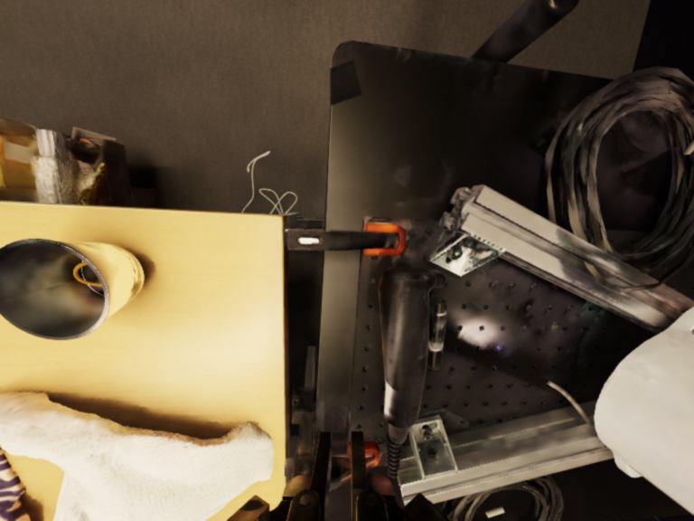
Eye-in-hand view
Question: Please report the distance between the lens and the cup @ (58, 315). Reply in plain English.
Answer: Relative to the camera, the cup @ (58, 315) sits at a depth of 7.5 in.

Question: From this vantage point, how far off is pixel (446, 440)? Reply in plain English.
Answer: In camera coordinates, pixel (446, 440) has a depth of 9.8 in.

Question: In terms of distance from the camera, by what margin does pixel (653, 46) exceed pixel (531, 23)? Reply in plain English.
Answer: The difference in camera distance, pixel (653, 46) minus pixel (531, 23), is 27.4 in.

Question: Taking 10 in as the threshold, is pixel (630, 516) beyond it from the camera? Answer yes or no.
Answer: yes

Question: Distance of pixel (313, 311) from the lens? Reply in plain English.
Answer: The picture puts pixel (313, 311) at a depth of 40.8 in.

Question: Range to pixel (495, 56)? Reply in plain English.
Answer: The camera's distance to pixel (495, 56) comes out to 8.5 in.

